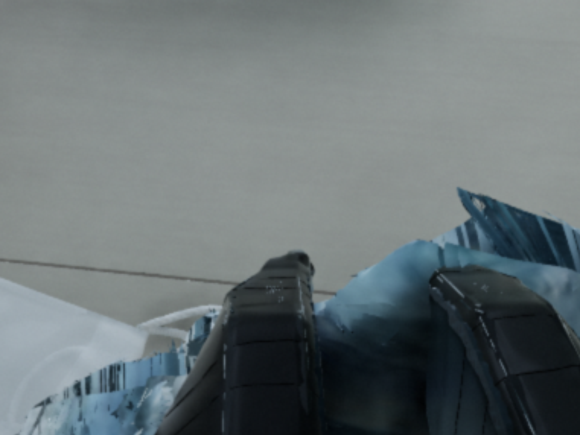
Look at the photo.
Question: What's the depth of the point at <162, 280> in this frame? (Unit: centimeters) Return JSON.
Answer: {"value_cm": 34.3}

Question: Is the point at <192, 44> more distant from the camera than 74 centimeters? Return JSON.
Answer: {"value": false}

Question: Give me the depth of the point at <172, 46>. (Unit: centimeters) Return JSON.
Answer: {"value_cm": 41.4}

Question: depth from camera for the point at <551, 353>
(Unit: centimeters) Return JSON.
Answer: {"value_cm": 7.0}

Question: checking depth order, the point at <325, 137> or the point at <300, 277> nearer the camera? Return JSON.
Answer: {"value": "point at <300, 277>"}

